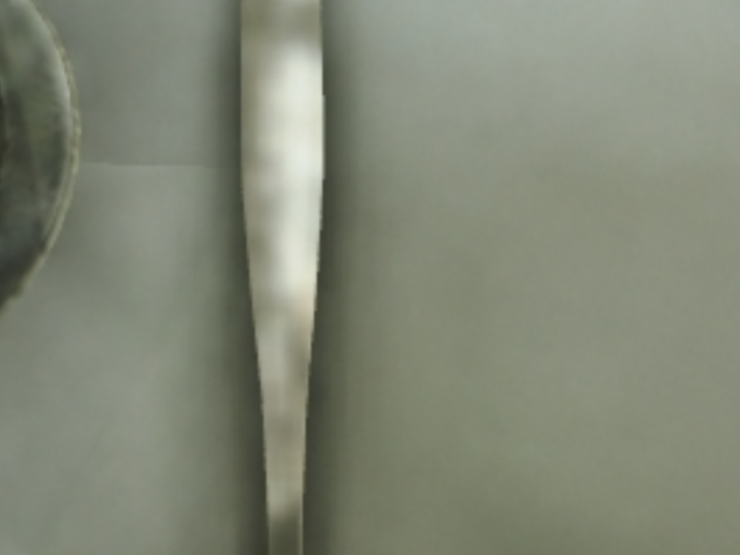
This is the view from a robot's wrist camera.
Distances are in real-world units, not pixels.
What is the direct line distance between the spot at (281, 385) and the spot at (276, 528)?
Answer:
0.024 m
Could you estimate how far the spot at (270, 180) is from the camera?
Answer:
0.226 m
Distance of the spot at (270, 270) from camera < 0.3 m?
Answer:
Yes
